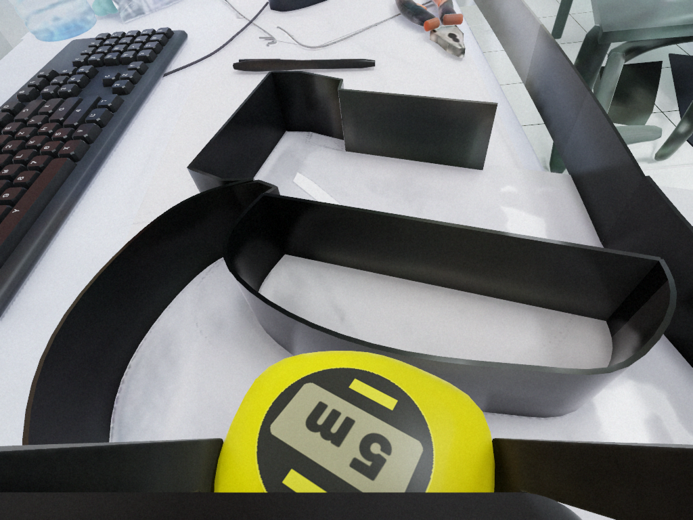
measured depth of the black keyboard located at (34,167):
12 inches
point-to-point distance point (572,517)–the black keyboard located at (34,167):
15 inches
depth diff the black rod located at (365,61) - point (258,472):
11 inches
farther from camera (point (572,517) vs the pliers located at (410,9)):
the pliers located at (410,9)
foreground pick, point (122,108) vs point (272,223):
point (272,223)
measured distance the black rod located at (365,61) to the pliers located at (410,9):
4 inches
point (367,246) distance from viewpoint:
8 inches
depth of point (33,427):
5 inches
